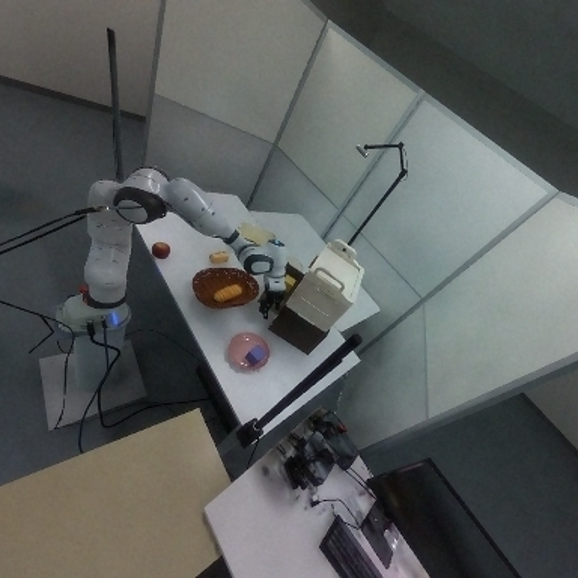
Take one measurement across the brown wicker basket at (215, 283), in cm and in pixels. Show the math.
Real size ≈ 33.1 cm
Edge pixels: (193, 288), (258, 288)
Size in pixels = 258 - 193 = 65 px
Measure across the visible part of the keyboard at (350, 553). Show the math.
Real size ≈ 12.9 cm
Edge pixels: (332, 565), (361, 546)
Size in pixels = sqrt((361 - 332)^2 + (565 - 546)^2) = 35 px
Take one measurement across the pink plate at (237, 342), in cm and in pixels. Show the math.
Real size ≈ 18.6 cm
Edge pixels: (229, 351), (269, 351)
Size in pixels = 269 - 229 = 40 px
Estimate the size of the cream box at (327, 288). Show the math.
Real size ≈ 44.6 cm
Edge pixels: (307, 320), (354, 249)
Size in pixels = sqrt((354 - 307)^2 + (320 - 249)^2) = 85 px
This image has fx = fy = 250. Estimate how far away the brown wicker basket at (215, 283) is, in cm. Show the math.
Depth = focal length * real size / size in pixels = 250 * 33.1 / 65 = 127.3 cm
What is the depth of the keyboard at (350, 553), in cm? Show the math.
Depth = focal length * real size / size in pixels = 250 * 12.9 / 35 = 92.1 cm
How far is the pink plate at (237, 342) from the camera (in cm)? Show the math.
Depth = focal length * real size / size in pixels = 250 * 18.6 / 40 = 116.2 cm
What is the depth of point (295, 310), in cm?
123.7
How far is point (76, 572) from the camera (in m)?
0.63
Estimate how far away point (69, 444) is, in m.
1.24
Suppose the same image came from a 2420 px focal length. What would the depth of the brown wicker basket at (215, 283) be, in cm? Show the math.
Depth = focal length * real size / size in pixels = 2420 * 33.1 / 65 = 1232.3 cm
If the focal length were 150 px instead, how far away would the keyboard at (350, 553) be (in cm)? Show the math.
Depth = focal length * real size / size in pixels = 150 * 12.9 / 35 = 55.3 cm
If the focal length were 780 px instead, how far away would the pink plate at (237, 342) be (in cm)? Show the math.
Depth = focal length * real size / size in pixels = 780 * 18.6 / 40 = 362.7 cm
